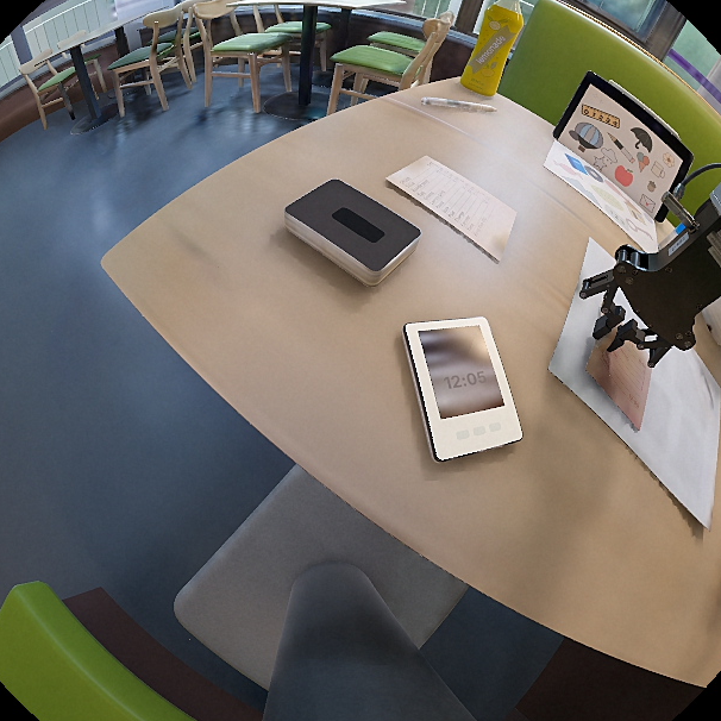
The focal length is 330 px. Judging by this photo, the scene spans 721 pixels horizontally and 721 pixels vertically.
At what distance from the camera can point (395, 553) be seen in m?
0.590

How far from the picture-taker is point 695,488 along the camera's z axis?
19.0cm

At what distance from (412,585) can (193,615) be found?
1.527 feet

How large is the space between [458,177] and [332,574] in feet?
1.924

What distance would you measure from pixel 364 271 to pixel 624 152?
56.1 cm

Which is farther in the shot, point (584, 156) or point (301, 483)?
point (301, 483)

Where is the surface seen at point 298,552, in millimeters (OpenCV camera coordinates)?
(-122, 380, 567)

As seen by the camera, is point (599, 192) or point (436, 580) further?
point (436, 580)

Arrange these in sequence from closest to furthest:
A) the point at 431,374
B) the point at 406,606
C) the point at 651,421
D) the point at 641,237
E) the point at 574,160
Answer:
the point at 431,374 → the point at 651,421 → the point at 641,237 → the point at 574,160 → the point at 406,606

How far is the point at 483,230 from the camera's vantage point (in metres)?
0.259

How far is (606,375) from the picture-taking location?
0.215m

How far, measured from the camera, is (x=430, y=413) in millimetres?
183

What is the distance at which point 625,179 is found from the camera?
1.220 feet

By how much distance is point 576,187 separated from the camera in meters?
0.337

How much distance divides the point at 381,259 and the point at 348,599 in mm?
392

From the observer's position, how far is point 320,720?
10.9 cm

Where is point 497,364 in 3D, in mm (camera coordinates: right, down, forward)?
(89, 3, 202)
